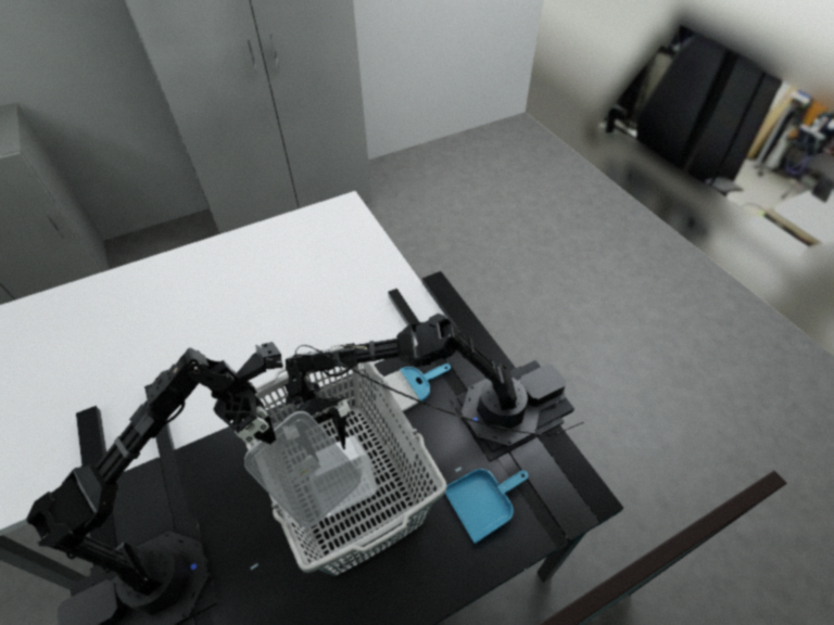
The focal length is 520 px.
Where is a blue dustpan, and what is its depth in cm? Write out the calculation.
Pixel: (468, 501)
Endpoints: (458, 515), (527, 475)
Span in pixels = √((527 - 458)² + (515 - 475)²) = 80 px
Physical span ≈ 19.9 cm
Depth = focal length · physical span / span in pixels = 520 · 19.9 / 80 = 129.3 cm
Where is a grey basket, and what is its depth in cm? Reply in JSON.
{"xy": [383, 533], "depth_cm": 102.7}
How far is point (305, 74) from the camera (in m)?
2.43
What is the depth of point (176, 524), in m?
1.27
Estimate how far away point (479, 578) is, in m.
1.19
